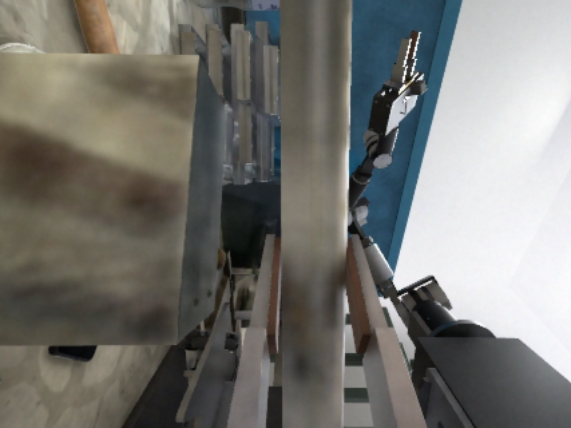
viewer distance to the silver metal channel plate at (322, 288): 12.3 centimeters
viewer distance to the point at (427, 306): 84.6 centimeters
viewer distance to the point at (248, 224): 105.2 centimeters
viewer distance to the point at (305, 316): 12.6 centimeters
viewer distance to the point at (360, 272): 11.1 centimeters
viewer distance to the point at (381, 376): 8.1 centimeters
